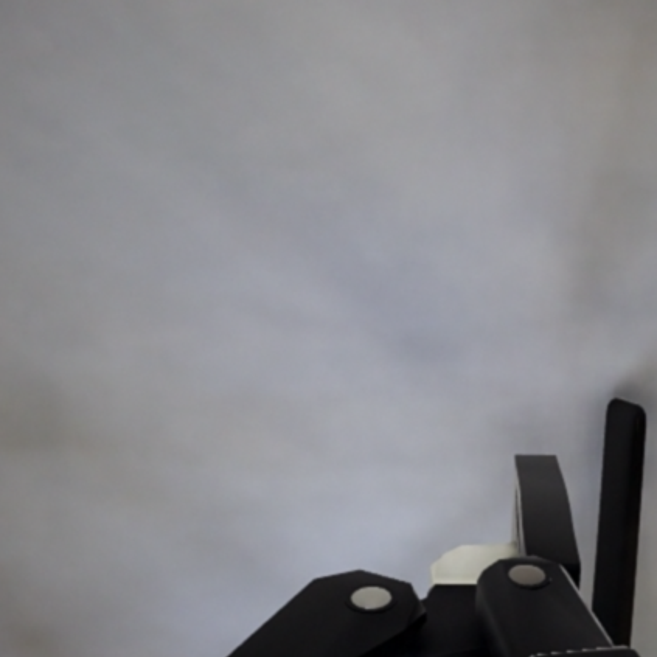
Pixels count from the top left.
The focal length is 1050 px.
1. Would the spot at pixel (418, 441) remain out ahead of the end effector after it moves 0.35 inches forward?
Yes
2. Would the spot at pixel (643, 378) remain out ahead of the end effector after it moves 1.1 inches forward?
No
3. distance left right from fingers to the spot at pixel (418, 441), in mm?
39 millimetres left
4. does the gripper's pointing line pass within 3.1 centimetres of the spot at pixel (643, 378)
Yes
